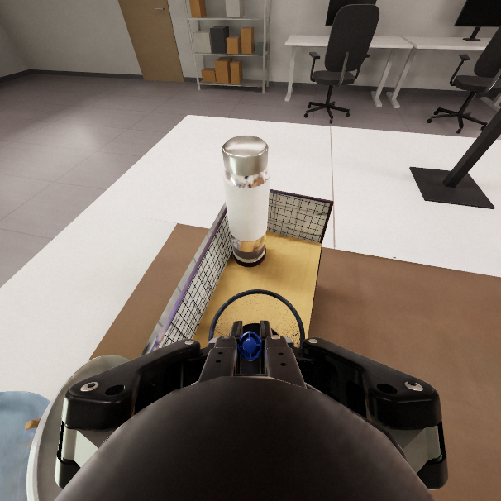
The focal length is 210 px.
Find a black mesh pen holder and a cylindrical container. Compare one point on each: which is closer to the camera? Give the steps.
Black mesh pen holder: at (276, 295), depth: about 22.6 cm
Cylindrical container: at (251, 203), depth: about 26.0 cm
Comparison: 22.6 < 26.0
Closer: black mesh pen holder
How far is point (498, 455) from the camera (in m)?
0.322
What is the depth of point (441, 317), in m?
0.457
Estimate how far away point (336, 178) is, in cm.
80.0
